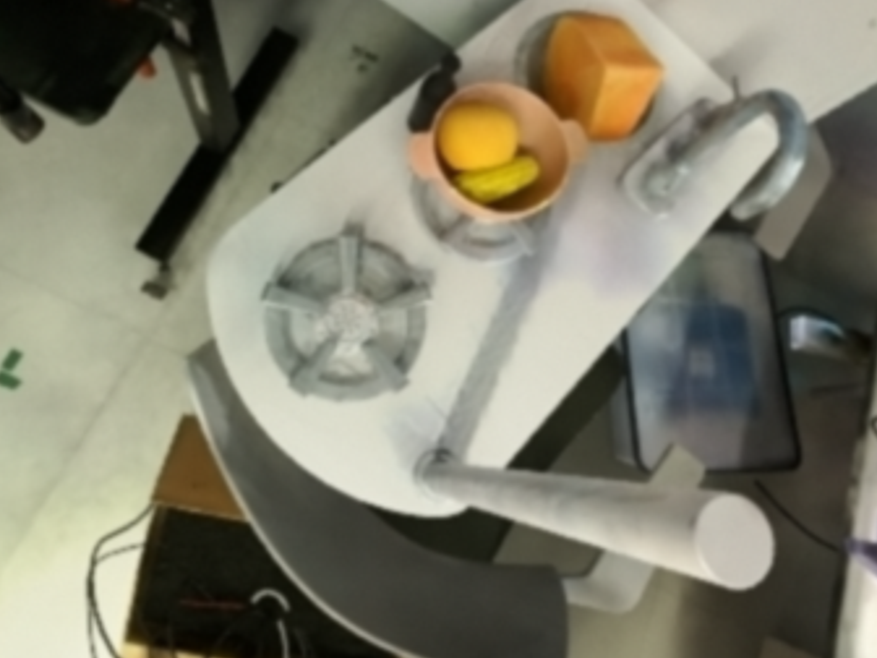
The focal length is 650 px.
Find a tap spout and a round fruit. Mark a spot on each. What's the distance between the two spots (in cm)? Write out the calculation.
Tap spout: pixel (786, 168), depth ≈ 49.3 cm
Round fruit: pixel (476, 121), depth ≈ 51.1 cm
Offset across the image ≈ 23.9 cm
Depth offset = 51.1 − 49.3 = 1.8 cm
Distance = √(offset across the image² + depth offset²) = √(23.9² + 1.8²) = 24.0 cm
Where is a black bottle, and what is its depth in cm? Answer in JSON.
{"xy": [431, 95], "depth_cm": 53.8}
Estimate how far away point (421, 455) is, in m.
0.52
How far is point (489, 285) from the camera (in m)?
0.57
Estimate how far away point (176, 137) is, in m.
1.48
